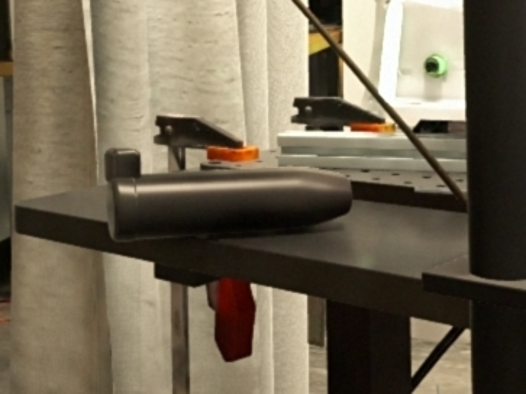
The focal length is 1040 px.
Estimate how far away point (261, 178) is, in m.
0.630
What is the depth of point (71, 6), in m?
1.289
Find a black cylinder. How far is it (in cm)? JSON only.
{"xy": [164, 218], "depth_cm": 61.5}
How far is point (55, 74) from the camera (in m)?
1.306
